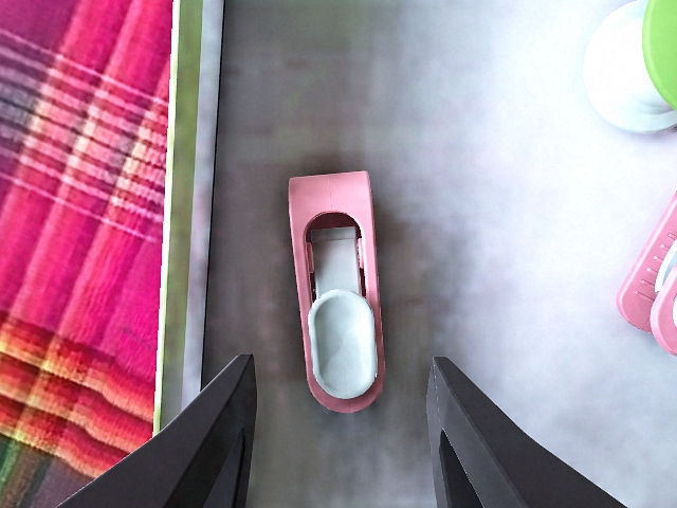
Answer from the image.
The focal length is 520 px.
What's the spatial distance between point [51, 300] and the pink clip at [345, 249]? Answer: 0.079 meters
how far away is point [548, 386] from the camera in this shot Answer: 0.134 meters
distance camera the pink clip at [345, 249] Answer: 0.115 meters
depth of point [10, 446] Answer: 0.139 meters
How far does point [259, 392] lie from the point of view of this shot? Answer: 0.135 meters
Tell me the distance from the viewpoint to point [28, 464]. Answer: 0.140 meters
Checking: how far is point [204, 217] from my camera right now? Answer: 0.122 meters
